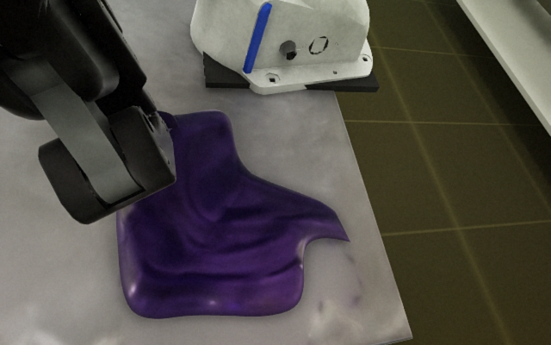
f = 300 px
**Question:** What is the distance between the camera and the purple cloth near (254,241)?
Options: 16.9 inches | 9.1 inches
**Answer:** 9.1 inches

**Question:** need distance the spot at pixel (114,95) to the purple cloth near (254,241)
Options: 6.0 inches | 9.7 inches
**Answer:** 6.0 inches

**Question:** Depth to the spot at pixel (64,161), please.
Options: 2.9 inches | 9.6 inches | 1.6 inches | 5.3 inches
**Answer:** 2.9 inches

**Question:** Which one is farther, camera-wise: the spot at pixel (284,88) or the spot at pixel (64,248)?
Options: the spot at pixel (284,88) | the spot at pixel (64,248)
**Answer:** the spot at pixel (284,88)

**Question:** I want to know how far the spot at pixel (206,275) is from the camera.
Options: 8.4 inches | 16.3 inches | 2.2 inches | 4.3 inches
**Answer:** 8.4 inches

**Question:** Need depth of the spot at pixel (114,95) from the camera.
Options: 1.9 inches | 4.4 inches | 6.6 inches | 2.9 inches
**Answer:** 4.4 inches

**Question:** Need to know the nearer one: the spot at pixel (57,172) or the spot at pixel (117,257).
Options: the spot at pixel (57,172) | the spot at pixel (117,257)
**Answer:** the spot at pixel (57,172)

